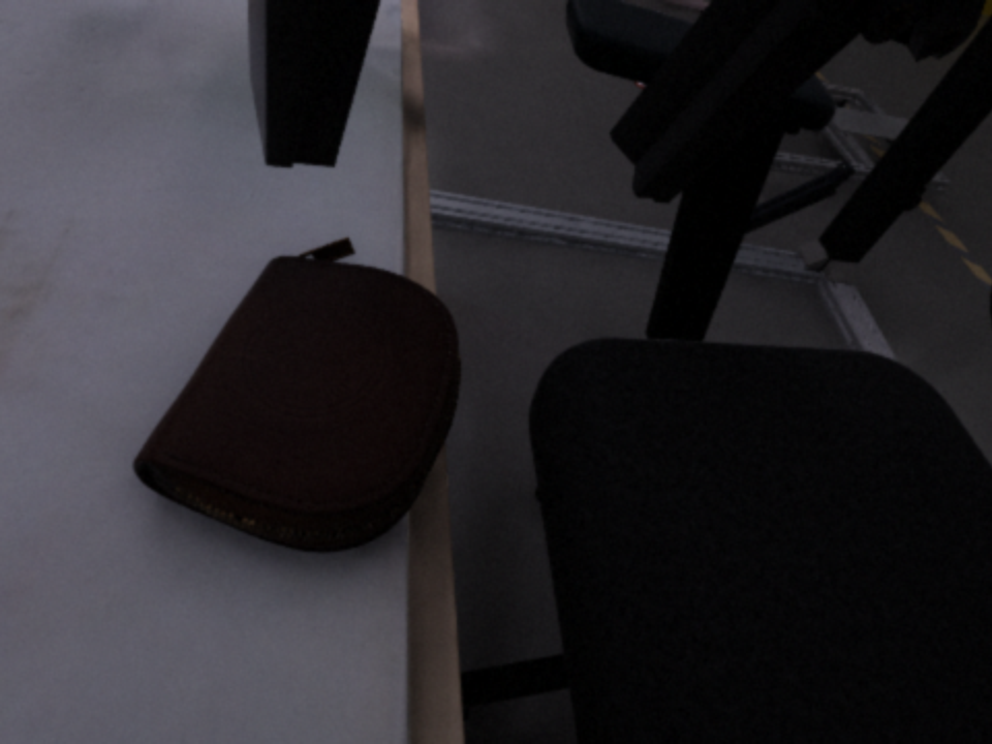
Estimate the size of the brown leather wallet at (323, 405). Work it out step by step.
Actual size ≈ 11.1 cm
Endpoints: (240, 530), (408, 279)
Size in the image = sqrt((408 - 240)^2 + (530 - 279)^2) = 302 px
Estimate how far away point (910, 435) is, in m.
0.568
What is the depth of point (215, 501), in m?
0.173
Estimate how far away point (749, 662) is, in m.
0.396
